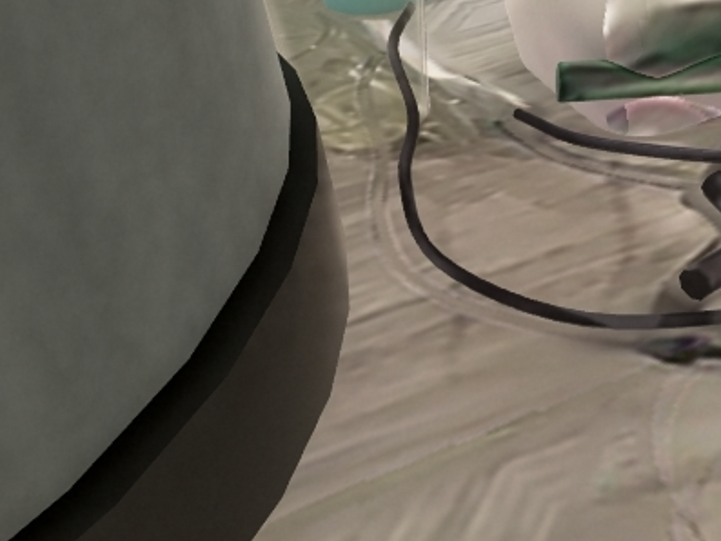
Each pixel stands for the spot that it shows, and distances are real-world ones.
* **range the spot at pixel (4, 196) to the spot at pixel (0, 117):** 1.0 cm
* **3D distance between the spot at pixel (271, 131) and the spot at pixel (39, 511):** 8.9 cm
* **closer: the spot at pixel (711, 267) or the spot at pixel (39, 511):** the spot at pixel (39, 511)
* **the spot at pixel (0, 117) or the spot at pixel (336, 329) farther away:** the spot at pixel (336, 329)
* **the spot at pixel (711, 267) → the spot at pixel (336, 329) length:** 13.8 cm
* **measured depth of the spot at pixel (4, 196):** 10.8 cm
